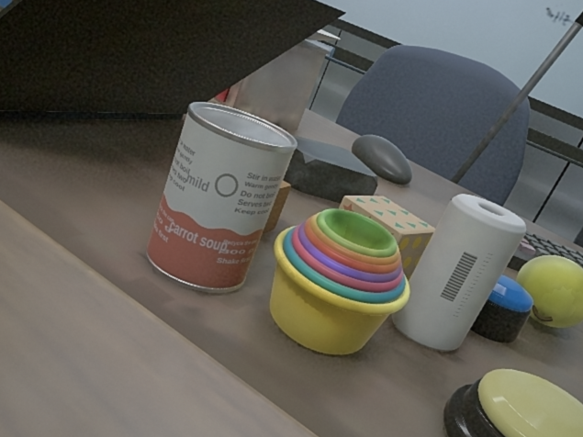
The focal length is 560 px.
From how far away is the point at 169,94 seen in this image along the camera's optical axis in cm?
56.3

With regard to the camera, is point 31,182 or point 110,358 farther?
point 31,182

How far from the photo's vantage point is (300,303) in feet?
0.99

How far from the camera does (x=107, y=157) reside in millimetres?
464

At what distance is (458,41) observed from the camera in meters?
1.55

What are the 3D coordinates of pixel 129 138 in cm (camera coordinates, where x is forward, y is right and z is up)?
(52.7, -15.2, 7.6)

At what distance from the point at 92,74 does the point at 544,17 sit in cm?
133.7

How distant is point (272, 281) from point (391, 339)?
8.6cm

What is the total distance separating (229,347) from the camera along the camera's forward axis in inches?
11.44

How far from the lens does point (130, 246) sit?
0.35 meters

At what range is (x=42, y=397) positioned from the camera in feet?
0.50

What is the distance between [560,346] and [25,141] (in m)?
0.45

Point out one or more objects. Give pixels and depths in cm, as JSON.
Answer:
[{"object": "purple stacking cup", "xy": [382, 278], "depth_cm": 30.3}, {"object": "white cylinder", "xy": [465, 255], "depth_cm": 34.1}, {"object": "yellow ball", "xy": [556, 302], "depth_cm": 44.6}, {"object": "teal stacking cup", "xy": [332, 288], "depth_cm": 29.2}, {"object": "stacking cup toy", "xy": [335, 332], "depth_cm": 30.5}]

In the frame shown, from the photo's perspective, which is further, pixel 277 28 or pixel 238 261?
pixel 277 28

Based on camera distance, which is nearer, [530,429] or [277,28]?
[530,429]

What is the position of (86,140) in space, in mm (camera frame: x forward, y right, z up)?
(480, -176, 67)

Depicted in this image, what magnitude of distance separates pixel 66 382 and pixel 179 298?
6.10 inches

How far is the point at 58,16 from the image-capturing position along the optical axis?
0.36m
